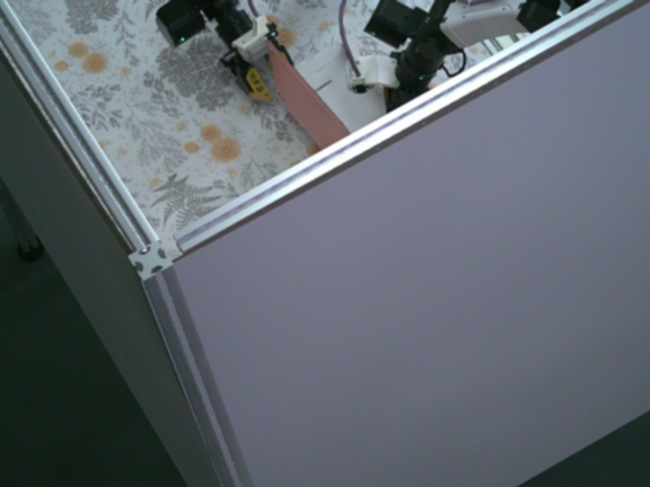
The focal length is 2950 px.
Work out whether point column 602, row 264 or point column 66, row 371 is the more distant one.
Point column 66, row 371 is deeper.
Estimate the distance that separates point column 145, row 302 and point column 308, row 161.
The distance is about 0.9 ft.
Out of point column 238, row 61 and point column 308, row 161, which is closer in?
It looks like point column 308, row 161 is nearer.
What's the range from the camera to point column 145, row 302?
Maybe 11.6 ft.
